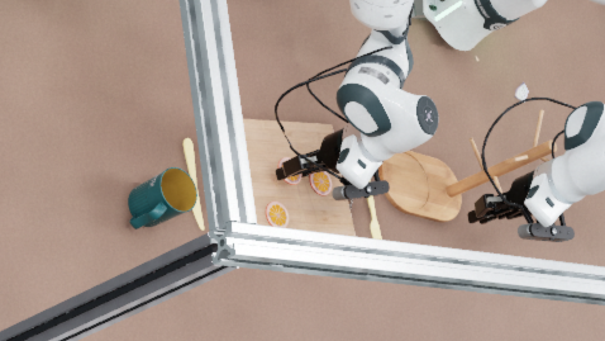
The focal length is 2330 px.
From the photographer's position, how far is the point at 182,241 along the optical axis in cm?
414.5

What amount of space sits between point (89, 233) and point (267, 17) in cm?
69.5

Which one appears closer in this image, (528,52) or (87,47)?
(87,47)

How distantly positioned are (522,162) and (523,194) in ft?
0.930

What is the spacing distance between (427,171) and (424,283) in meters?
1.810

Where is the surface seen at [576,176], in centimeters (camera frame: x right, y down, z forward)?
(48.7, 1.1, 414.1)

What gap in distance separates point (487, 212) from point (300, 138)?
0.383 m

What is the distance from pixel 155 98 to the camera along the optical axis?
13.821ft

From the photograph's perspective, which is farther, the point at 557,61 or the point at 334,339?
the point at 557,61

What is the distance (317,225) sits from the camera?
436.3 centimetres

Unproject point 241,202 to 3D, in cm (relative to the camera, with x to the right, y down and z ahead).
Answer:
(-6.9, 3.6, 263.8)

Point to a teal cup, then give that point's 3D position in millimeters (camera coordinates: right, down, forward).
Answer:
[149, 200], at (-264, 53, 4038)

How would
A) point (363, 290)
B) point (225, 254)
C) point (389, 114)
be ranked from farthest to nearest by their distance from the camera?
point (363, 290)
point (389, 114)
point (225, 254)

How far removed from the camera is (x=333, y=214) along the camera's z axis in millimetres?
4402

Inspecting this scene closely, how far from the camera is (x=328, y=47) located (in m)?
4.574

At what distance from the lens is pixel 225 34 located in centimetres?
269.7

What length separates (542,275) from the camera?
296.1 cm

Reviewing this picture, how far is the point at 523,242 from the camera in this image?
15.692 ft
